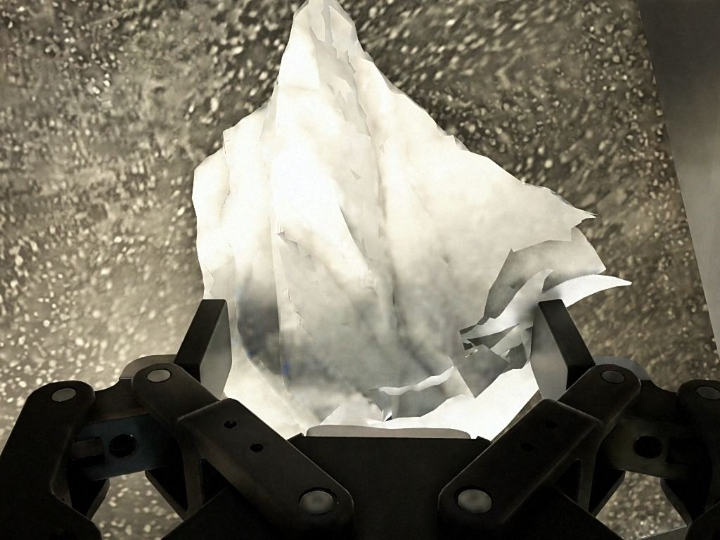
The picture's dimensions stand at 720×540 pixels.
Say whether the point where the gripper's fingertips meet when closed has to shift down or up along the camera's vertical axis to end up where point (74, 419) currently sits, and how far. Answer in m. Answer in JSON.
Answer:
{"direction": "down", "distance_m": 0.019}

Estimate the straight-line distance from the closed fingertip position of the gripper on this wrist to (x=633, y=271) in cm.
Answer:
10.5

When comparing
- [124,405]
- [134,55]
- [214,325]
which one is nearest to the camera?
[124,405]

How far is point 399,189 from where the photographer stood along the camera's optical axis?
0.20 meters

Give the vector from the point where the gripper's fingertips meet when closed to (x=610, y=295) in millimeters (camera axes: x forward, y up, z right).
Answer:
(50, 2, 84)

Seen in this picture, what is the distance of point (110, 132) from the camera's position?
0.26 metres

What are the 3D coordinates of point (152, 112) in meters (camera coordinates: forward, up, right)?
(0.261, 0.054, -0.071)

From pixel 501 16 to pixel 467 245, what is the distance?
0.351ft

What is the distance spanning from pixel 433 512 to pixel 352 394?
0.05 metres

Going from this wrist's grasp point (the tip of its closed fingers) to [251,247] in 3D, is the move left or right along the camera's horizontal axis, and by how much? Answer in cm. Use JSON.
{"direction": "left", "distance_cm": 3.6}

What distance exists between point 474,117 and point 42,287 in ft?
0.53

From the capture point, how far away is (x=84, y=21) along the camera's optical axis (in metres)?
0.26

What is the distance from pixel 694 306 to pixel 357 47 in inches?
6.10

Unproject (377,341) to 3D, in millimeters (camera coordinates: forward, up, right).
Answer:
(194, -18, 4)

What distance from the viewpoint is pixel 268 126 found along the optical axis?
20.1 cm

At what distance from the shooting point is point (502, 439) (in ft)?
0.46

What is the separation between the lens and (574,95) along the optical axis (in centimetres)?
26.8

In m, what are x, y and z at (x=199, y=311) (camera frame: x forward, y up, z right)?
(0.199, -0.011, -0.042)

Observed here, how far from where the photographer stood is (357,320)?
0.631 ft

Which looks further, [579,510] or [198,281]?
[198,281]

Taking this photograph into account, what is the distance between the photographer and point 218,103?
0.859 ft

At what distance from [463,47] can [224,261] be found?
11.1 centimetres

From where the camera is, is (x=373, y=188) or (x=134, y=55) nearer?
(x=373, y=188)

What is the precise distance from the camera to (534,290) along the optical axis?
0.657ft

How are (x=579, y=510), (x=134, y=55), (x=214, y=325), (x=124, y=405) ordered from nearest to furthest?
1. (x=579, y=510)
2. (x=124, y=405)
3. (x=214, y=325)
4. (x=134, y=55)

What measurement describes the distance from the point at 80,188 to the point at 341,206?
11.6 cm
